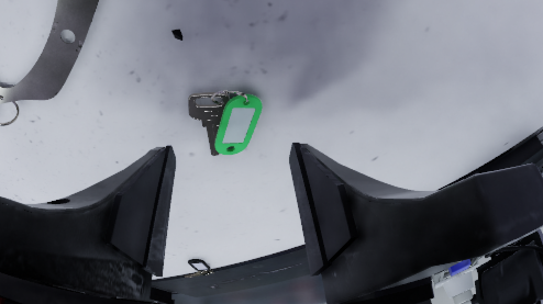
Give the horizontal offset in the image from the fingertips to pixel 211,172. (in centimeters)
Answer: 1.5 centimeters to the left
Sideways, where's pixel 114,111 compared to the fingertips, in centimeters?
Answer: 6.8 centimeters to the left
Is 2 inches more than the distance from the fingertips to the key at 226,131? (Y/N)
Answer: Y
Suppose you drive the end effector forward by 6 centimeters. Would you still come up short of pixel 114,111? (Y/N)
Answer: N
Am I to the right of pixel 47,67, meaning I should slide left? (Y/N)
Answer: Y
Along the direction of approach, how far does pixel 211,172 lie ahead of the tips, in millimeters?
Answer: 20 millimeters
